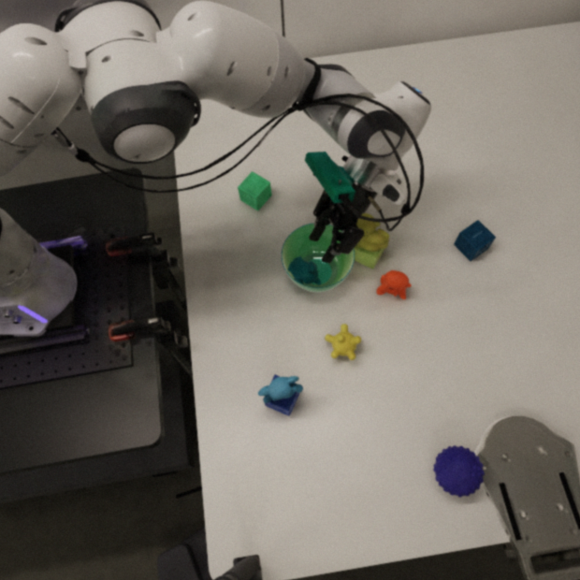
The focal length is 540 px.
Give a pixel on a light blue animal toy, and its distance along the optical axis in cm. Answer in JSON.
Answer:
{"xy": [283, 388], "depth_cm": 94.3}

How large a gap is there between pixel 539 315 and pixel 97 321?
0.892 meters

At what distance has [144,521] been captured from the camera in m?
1.673

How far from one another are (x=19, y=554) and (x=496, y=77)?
1.941 metres

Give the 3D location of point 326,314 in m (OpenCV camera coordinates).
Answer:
(0.076, 0.053, 1.140)

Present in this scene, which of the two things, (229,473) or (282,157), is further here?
(282,157)

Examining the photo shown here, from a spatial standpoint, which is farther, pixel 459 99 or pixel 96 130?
pixel 459 99

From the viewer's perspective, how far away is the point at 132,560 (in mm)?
1629

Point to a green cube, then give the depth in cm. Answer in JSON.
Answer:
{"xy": [251, 187], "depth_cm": 121.1}

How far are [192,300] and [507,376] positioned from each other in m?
0.668

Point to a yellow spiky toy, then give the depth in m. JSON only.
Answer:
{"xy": [339, 341], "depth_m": 1.055}

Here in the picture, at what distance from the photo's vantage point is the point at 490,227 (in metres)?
1.212

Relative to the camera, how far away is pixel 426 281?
3.819 ft

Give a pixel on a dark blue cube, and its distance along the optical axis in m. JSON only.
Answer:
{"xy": [474, 244], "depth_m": 1.136}

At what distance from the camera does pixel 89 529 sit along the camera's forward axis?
5.476 feet

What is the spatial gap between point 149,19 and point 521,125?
39.83 inches

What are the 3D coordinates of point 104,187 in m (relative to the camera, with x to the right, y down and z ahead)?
(-0.403, -0.222, 1.167)

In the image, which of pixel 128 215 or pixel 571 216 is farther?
pixel 571 216

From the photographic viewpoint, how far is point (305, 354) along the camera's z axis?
1.107 m

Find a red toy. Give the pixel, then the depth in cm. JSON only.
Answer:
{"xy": [395, 282], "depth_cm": 108.5}

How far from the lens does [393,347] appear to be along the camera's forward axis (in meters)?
1.106

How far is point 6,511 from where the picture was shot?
5.569ft

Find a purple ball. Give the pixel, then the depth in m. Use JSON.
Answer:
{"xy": [458, 474], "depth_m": 0.925}
